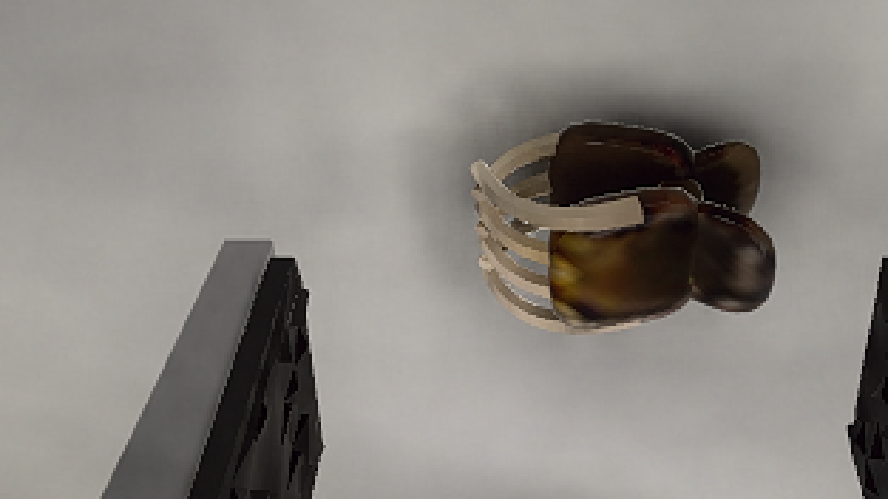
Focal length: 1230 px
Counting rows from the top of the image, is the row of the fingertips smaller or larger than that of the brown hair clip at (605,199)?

larger

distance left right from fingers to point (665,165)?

right by 0.007 metres

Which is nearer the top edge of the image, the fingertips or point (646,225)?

point (646,225)

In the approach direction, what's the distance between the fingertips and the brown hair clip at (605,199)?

0.008 metres

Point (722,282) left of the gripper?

no

